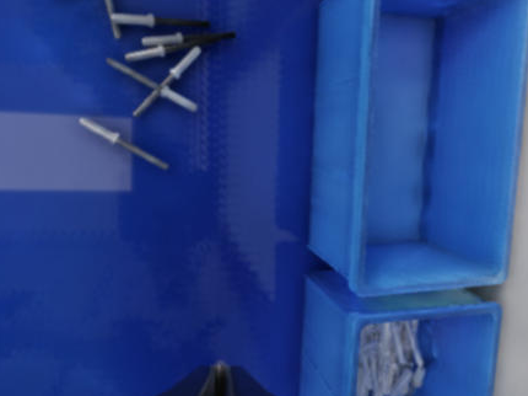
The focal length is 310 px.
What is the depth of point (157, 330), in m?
0.174
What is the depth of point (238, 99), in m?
0.171
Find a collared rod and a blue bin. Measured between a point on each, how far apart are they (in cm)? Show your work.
Collared rod: pixel (197, 23), depth: about 15.9 cm
Blue bin: pixel (452, 83), depth: about 17.6 cm
Offset in the image plane: about 14.4 cm
Depth offset = 17.6 - 15.9 = 1.7 cm
Distance = sqrt(offset in the image plane^2 + depth offset^2) = sqrt(14.4^2 + 1.7^2) = 14.5 cm
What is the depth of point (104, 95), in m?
0.158
